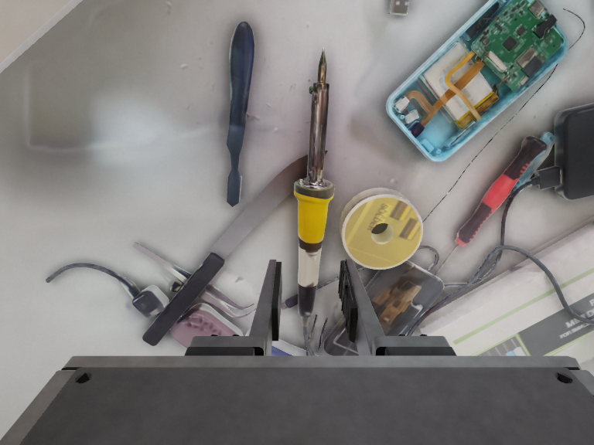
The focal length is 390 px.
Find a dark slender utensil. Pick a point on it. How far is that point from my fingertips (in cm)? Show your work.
Where the fingertips would meet: pixel (310, 275), depth ≈ 22.3 cm
Dark slender utensil: pixel (240, 81), depth ≈ 27.1 cm
Forward = object depth − fingertip depth = 27.1 − 22.3 = 4.8 cm
Right of the fingertips ≈ -4.8 cm
Down from the fingertips ≈ -12.9 cm
Distance = √(forward² + right² + down²) = √(4.8² + (-4.8)² + (-12.9)²) = 14.6 cm
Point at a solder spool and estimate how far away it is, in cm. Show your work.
Position in the image: (365, 212)
Opposite edges: (368, 189), (394, 267)
Apparent size = √((394 − 368)² + (267 − 189)²) = 82 px
Actual size ≈ 6.7 cm
Depth = focal length × actual size / apparent size = 390 × 6.7 / 82 = 31.9 cm
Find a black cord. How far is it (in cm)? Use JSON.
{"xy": [527, 256], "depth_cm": 32.0}
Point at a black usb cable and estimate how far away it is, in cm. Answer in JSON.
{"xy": [547, 175], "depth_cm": 30.1}
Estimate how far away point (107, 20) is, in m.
0.273
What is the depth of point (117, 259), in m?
0.338
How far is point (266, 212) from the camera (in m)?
0.318
